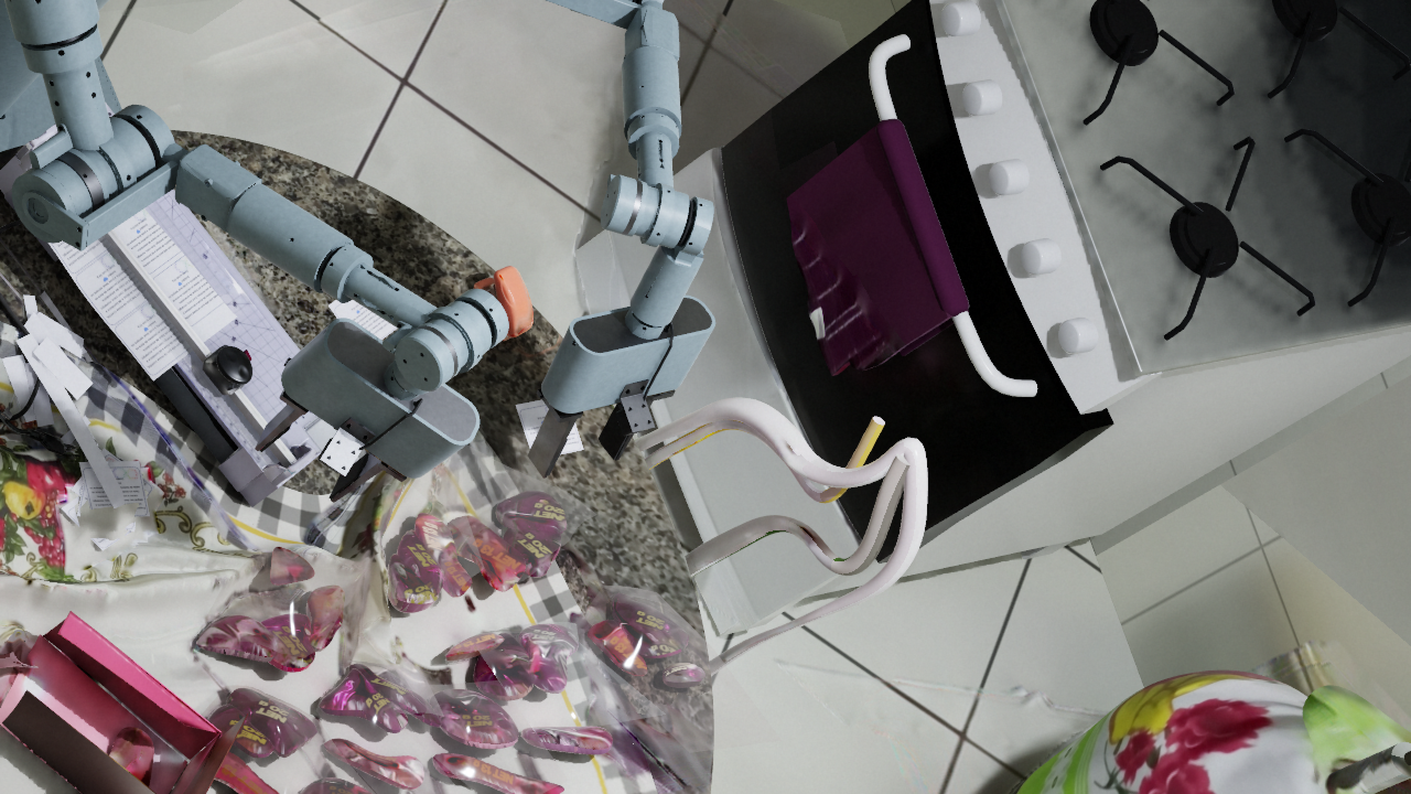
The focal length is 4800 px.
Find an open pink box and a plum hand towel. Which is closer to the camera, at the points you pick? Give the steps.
Open pink box: at (69, 720), depth ≈ 424.8 cm
Plum hand towel: at (887, 264), depth ≈ 514.1 cm
Depths: 424.8 < 514.1
Closer to the camera: open pink box
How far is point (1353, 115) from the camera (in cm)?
526.6
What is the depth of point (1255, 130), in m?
5.176
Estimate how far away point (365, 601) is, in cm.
443.9
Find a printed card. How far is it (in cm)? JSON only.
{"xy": [135, 485], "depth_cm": 437.0}
